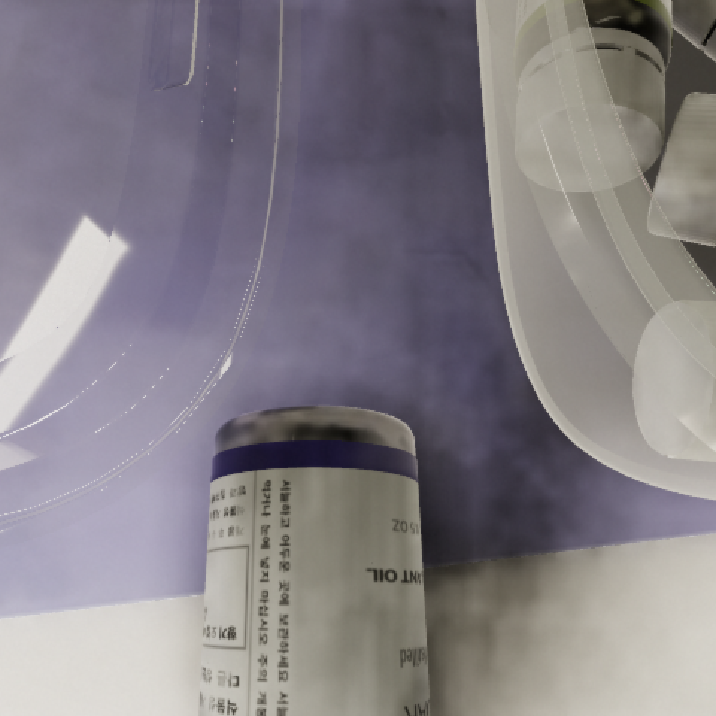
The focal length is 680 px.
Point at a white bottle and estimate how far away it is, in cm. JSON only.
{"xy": [354, 589], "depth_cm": 6.4}
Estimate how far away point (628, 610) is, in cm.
9.7
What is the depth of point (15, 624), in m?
0.095
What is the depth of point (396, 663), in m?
0.064
